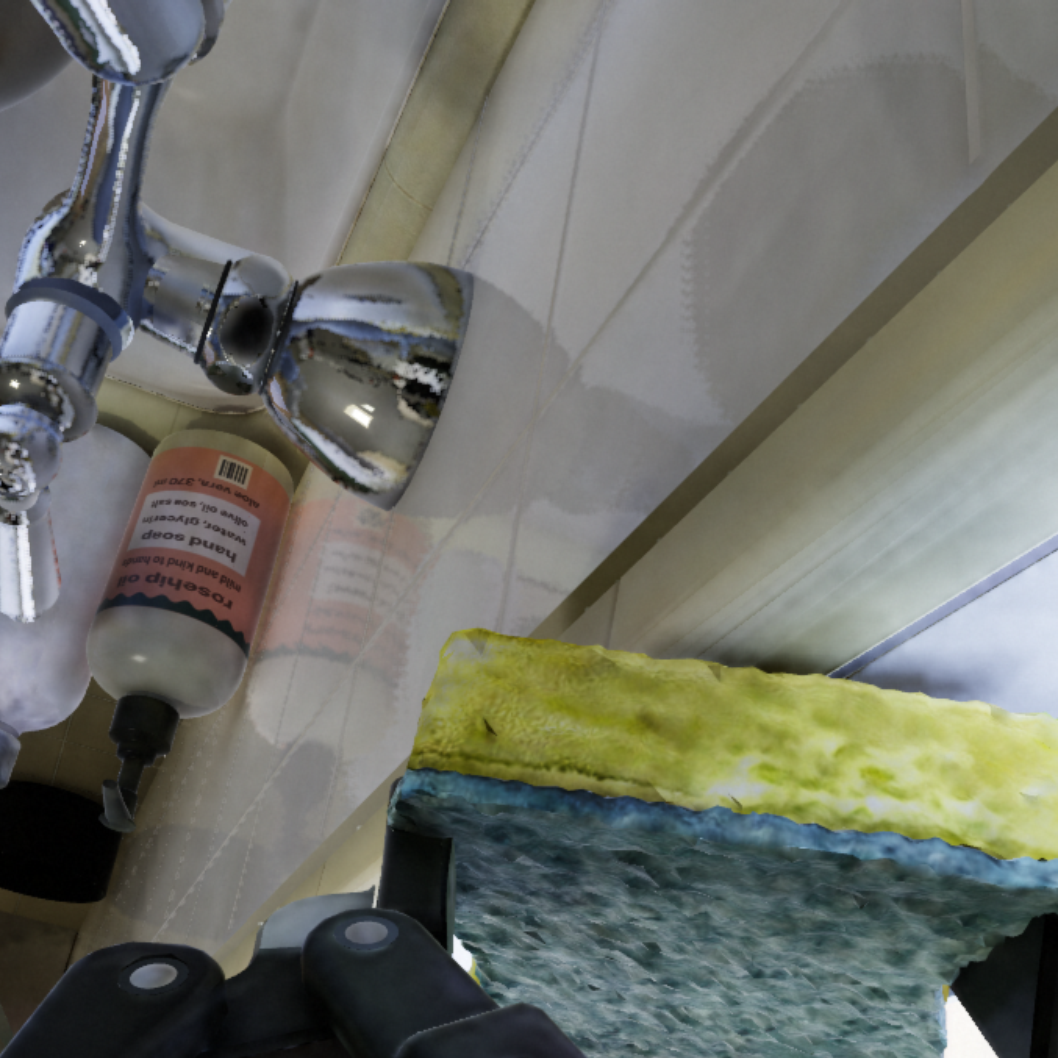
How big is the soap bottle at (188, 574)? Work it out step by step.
Real size ≈ 12.6 cm
Opposite edges: (153, 696), (230, 434)
Apparent size = √((230 - 153)² + (696 - 434)²) = 273 px
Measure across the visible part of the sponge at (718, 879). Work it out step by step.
Real size ≈ 6.7 cm
Opposite edges: (387, 824), (1023, 930)
Apparent size = √((1023 - 387)² + (930 - 824)²) = 645 px
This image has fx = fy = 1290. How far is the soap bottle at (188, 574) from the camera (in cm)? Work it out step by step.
Distance from the camera = focal length × real size / apparent size = 1290 × 12.6 / 273 = 59.5 cm
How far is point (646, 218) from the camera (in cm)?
19.8
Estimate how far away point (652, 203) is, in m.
0.198
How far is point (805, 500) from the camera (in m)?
0.127
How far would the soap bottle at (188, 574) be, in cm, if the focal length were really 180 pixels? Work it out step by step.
Distance from the camera = focal length × real size / apparent size = 180 × 12.6 / 273 = 8.3 cm
